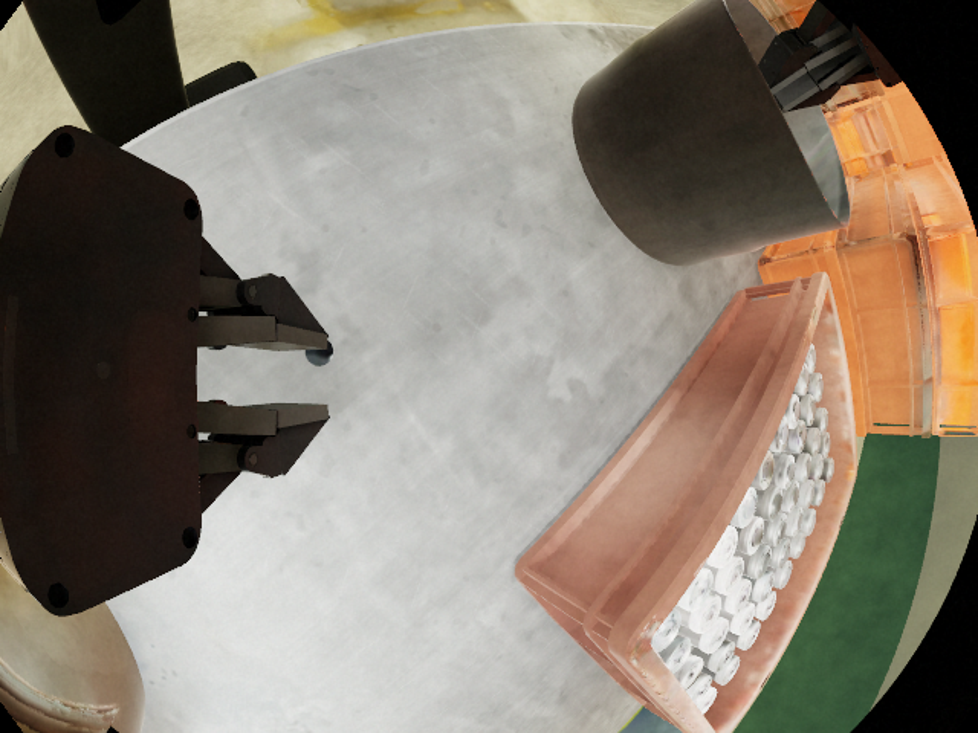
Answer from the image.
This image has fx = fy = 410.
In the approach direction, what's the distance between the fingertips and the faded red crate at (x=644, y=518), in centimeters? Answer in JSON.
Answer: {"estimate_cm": 10.3}
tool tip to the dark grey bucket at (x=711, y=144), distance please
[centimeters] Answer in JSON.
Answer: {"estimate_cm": 26.9}
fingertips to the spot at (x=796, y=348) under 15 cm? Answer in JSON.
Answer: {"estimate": false}
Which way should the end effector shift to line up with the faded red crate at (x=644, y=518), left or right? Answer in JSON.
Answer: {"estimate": "right"}
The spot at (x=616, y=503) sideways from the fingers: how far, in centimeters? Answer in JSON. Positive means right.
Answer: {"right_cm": 15.8}
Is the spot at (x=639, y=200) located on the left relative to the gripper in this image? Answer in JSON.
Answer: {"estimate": false}
